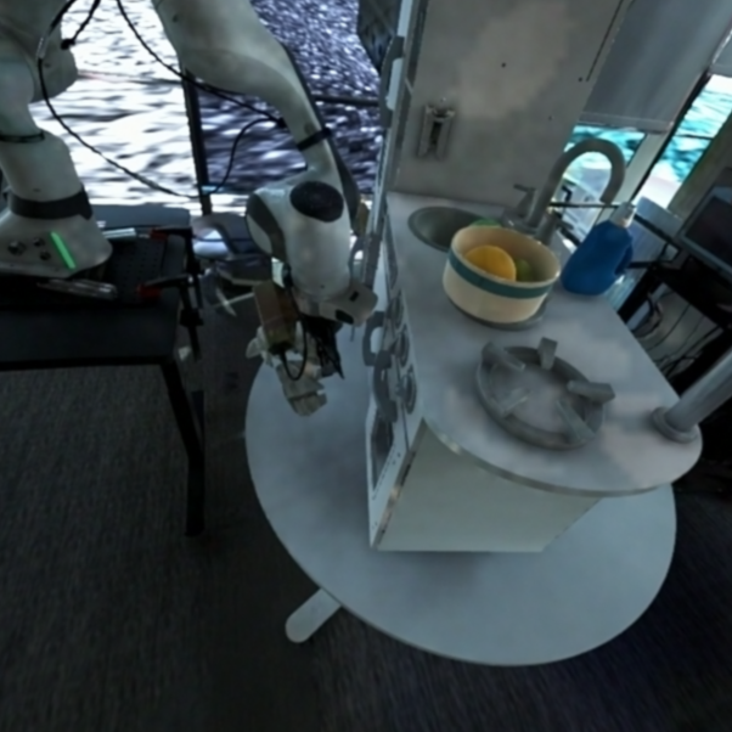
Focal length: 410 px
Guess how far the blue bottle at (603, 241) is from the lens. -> 51.8 cm
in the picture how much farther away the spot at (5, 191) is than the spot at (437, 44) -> 17.8 cm
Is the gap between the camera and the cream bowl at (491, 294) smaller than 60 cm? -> yes
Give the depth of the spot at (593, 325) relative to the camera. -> 53.2 cm
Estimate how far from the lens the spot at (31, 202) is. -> 75.0 cm
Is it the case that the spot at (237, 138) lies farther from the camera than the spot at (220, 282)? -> no
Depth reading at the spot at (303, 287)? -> 58.6 cm
